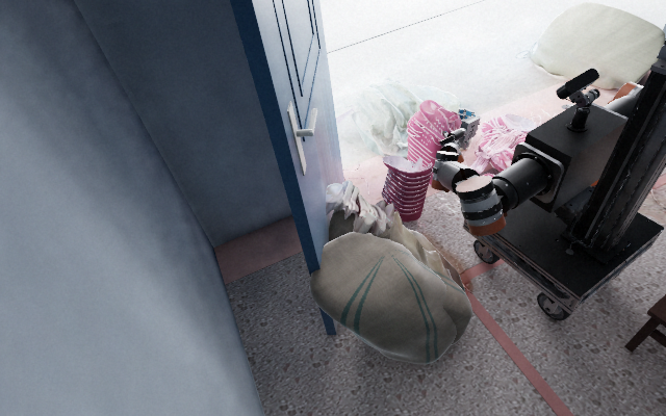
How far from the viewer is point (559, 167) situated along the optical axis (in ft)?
4.436

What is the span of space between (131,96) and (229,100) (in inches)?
15.41

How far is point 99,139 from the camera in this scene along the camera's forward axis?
0.961 meters

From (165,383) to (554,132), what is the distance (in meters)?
1.423

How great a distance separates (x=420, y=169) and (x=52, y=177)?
1787mm

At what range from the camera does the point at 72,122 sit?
0.824m

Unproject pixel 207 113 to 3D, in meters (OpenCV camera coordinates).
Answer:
(-0.558, -0.419, 1.793)

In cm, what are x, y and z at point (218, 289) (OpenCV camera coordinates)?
(-52.2, 37.1, 182.7)

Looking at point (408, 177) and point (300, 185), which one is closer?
point (300, 185)

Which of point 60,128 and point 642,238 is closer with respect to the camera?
point 60,128

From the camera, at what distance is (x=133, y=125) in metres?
1.470

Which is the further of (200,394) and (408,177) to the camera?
(408,177)

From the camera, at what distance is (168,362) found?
0.791 metres

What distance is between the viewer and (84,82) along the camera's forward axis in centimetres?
104.7

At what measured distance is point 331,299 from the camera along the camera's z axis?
4.577ft

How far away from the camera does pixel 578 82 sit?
4.377 ft

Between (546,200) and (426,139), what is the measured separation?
0.896 metres

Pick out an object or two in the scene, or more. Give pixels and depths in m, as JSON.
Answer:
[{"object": "beige stuffed sack", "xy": [405, 325], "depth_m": 1.404}, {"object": "low wooden stool", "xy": [651, 326], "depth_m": 1.503}, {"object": "blue door", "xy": [292, 95], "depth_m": 1.129}]
